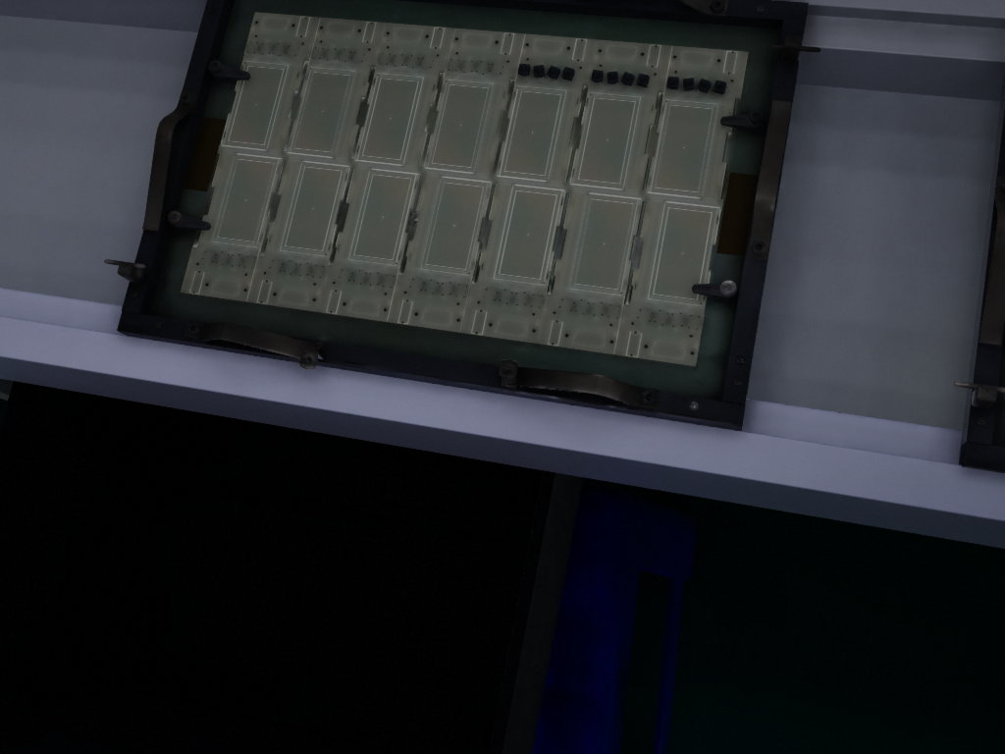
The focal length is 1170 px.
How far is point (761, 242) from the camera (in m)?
0.621
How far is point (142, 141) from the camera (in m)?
0.789
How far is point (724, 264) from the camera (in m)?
0.637
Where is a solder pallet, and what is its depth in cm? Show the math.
Pixel: (220, 57)
Edge pixels: (157, 128), (775, 217)
Span in pixels = √((775 − 157)² + (217 − 128)²) = 624 px
Real span ≈ 37.4 cm
Depth = focal length × real span / span in pixels = 1170 × 37.4 / 624 = 70.1 cm
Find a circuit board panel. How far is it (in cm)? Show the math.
Pixel: (444, 271)
Edge pixels: (221, 137), (722, 209)
Span in pixels = √((722 − 221)² + (209 − 137)²) = 506 px
Real span ≈ 30.6 cm
Depth = focal length × real span / span in pixels = 1170 × 30.6 / 506 = 70.8 cm
